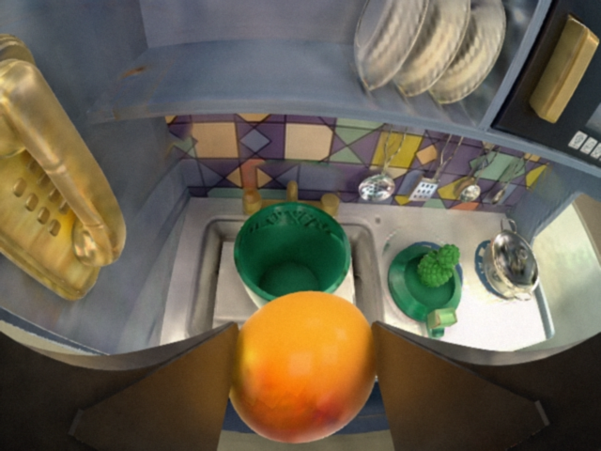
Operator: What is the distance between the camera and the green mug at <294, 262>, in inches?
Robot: ~12.8 inches.
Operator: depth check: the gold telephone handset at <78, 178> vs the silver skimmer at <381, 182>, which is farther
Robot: The silver skimmer.
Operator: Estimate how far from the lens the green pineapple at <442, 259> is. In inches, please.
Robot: ~10.6 inches.
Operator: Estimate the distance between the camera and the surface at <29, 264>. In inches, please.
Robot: ~3.5 inches.
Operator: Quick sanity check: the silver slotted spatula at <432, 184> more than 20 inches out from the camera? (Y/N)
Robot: N.
